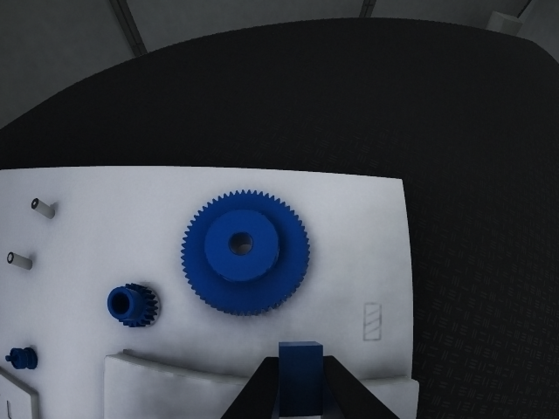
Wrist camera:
Camera-to-point at 220,372 range? No need to be exact.
=> About 11 centimeters from the camera.
For this image, determine the depth of the blue plug block @ 293,378. No need to be exact.
=> I'd estimate 6 centimeters.
I want to know how far the point at 341,346 is from the camera. No need to be exact.
=> 12 centimeters, roughly.
Work out how far the point at 495,305 is from the camera's viewpoint. No need to be exact.
=> 13 centimeters.
For the log: distance between the point at 220,372 and the blue plug block @ 293,378? No need to be exact.
=> Approximately 7 centimeters.
distance from camera to the point at 244,296? No need to be exact.
=> Looks like 12 centimeters.
Between the point at 124,318 and the point at 405,147, which is nearer the lens?
=> The point at 124,318 is the nearer one.
